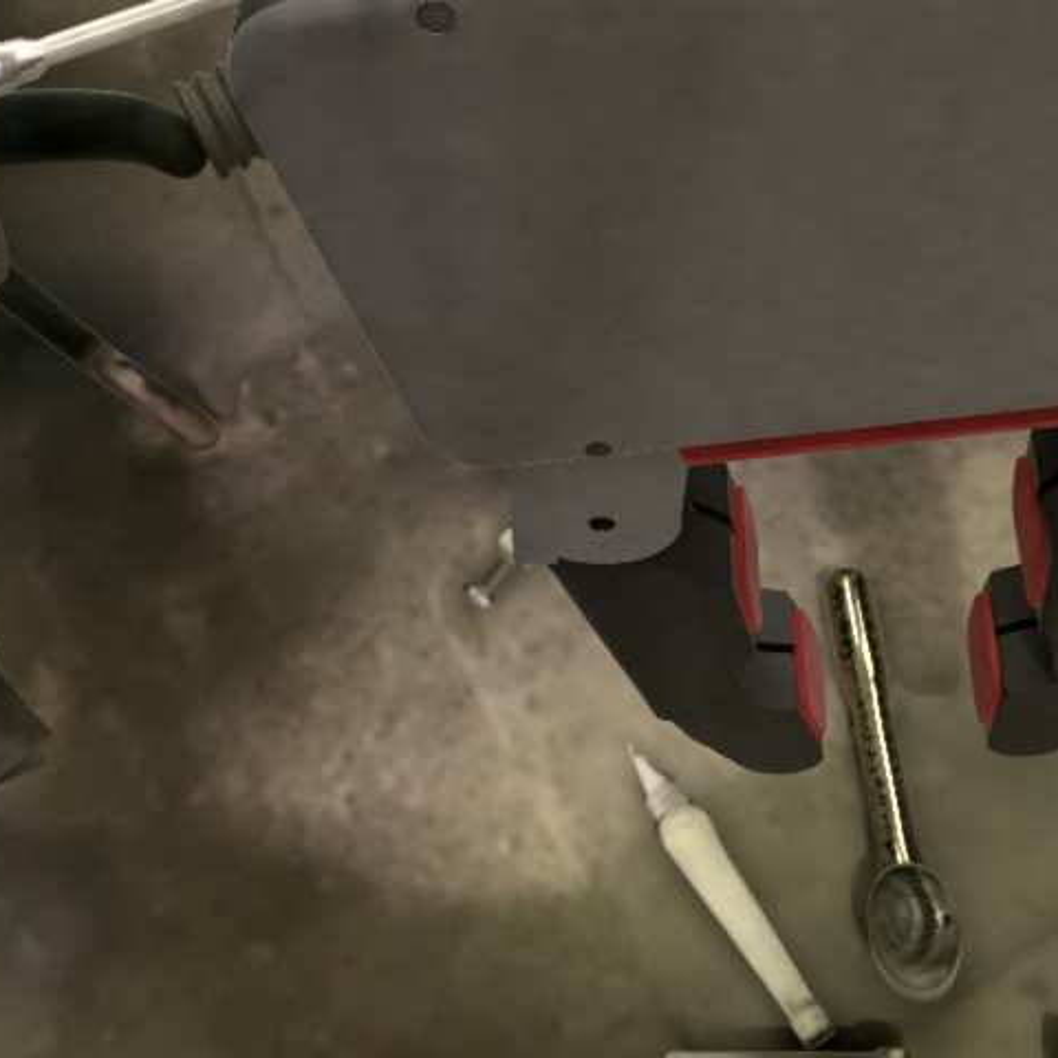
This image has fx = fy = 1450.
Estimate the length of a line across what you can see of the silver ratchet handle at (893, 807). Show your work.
Physical size: about 15.6 cm
Endpoints: (854, 568), (926, 1002)
Apparent size = sqrt((926 - 854)^2 + (1002 - 568)^2) = 440 px
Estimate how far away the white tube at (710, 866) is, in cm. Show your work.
Physical size: about 12.2 cm
Endpoints: (626, 746), (830, 1036)
Apparent size = sqrt((830 - 626)^2 + (1036 - 746)^2) = 355 px
Depth = focal length * physical size / apparent size = 1450 * 12.2 / 355 = 49.8 cm
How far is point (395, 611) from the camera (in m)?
0.590
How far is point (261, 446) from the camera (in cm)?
64.8
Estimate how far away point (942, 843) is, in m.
0.499
